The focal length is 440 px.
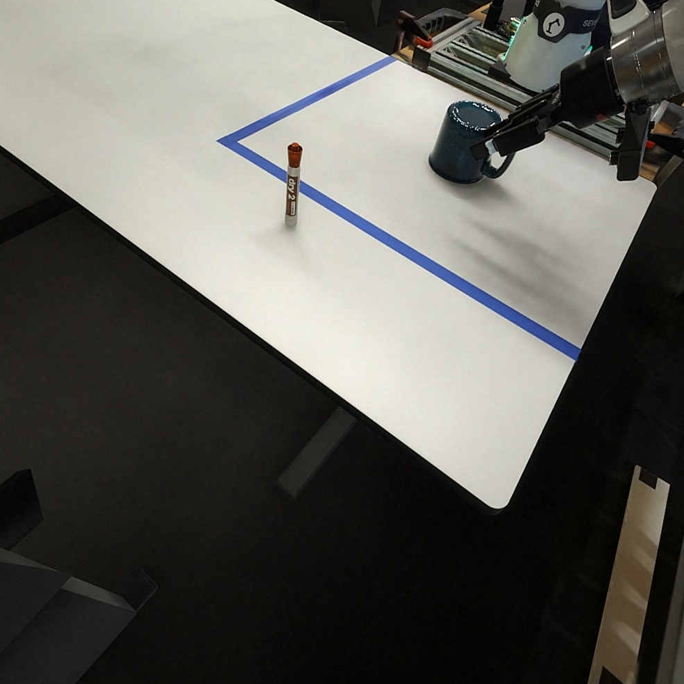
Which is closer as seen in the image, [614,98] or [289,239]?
[614,98]

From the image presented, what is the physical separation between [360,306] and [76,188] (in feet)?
1.407

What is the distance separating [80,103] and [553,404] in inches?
33.36

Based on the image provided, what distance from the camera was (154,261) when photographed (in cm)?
56.3

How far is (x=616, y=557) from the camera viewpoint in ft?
3.861

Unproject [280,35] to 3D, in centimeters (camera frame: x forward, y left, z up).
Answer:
(96.3, 13.7, 67.8)

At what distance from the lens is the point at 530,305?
1.980 feet

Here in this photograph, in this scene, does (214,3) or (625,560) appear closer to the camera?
(214,3)

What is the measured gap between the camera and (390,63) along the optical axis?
0.961 metres

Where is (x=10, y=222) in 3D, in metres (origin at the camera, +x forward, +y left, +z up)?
(1.497, 1.126, 0.408)

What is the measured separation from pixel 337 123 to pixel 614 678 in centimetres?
135.1

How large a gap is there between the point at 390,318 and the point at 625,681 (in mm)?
1107

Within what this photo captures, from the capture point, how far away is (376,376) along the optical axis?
506 mm

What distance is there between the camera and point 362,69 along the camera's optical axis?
928 millimetres

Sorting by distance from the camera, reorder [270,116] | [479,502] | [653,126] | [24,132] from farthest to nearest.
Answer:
[270,116]
[24,132]
[653,126]
[479,502]

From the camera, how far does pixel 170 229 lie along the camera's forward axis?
59.0cm

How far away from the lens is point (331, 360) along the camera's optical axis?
0.509 metres
